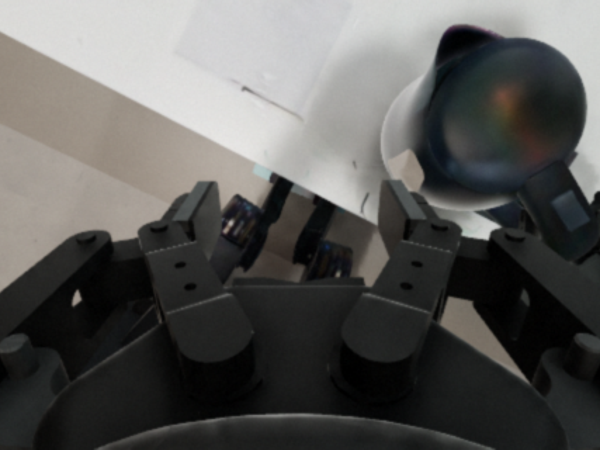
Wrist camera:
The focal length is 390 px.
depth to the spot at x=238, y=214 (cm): 75.6
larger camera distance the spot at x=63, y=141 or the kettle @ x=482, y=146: spot at x=63, y=141
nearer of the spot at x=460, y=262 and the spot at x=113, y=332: spot at x=460, y=262
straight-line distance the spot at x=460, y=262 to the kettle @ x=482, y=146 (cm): 21.6
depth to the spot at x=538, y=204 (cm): 30.1
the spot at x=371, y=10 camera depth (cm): 48.1
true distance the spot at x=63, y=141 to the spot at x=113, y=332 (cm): 77.4
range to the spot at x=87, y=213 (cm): 131.3
